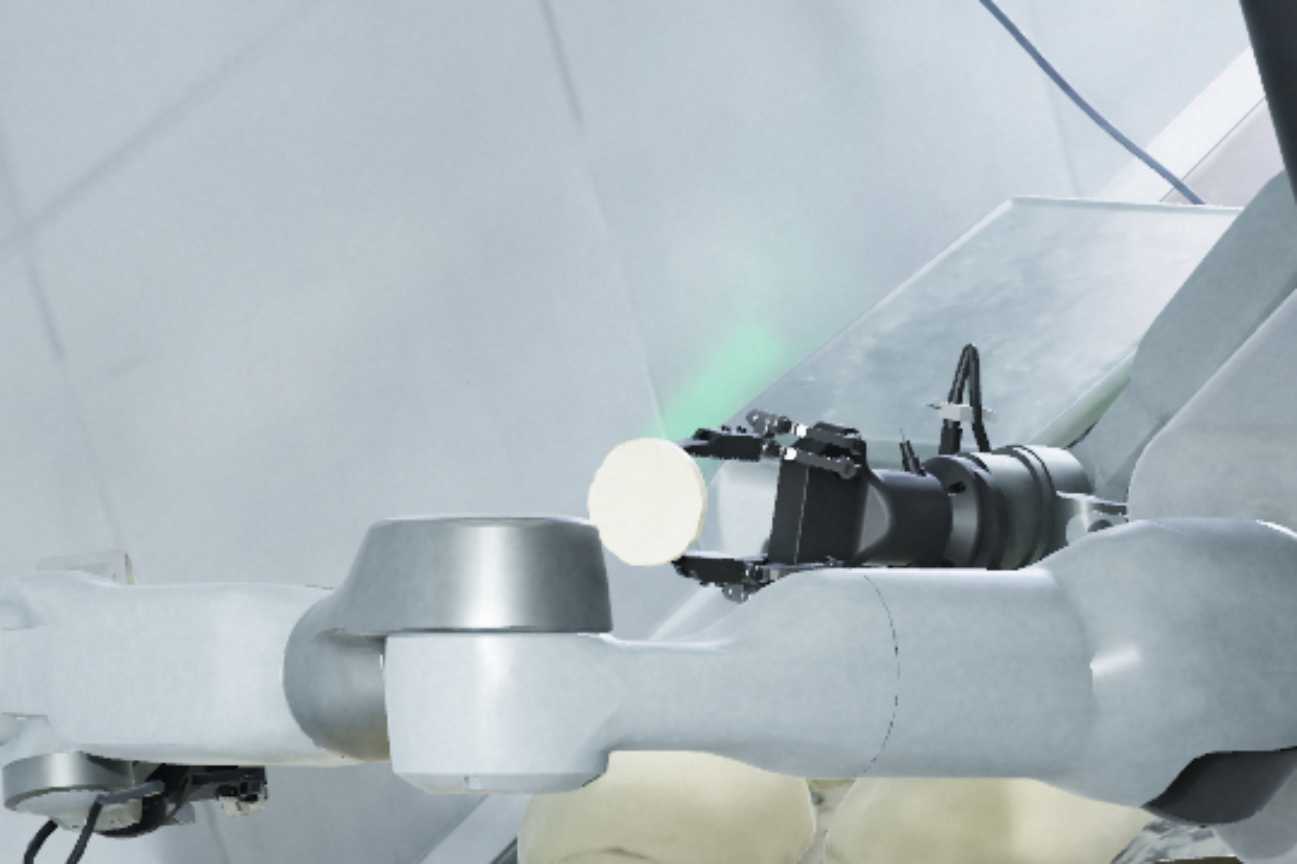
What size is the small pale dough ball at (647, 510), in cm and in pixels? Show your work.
Real size ≈ 6.4 cm
Edge pixels: (647, 438), (647, 565)
Size in the image = 565 − 438 = 127 px
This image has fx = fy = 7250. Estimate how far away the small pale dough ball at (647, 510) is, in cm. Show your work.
Depth = focal length × real size / size in the image = 7250 × 6.4 / 127 = 365.4 cm
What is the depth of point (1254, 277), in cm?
376.8
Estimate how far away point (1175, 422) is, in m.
3.197
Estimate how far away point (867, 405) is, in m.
4.395
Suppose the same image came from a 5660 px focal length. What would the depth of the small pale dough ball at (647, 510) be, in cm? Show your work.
Depth = focal length × real size / size in the image = 5660 × 6.4 / 127 = 285.2 cm
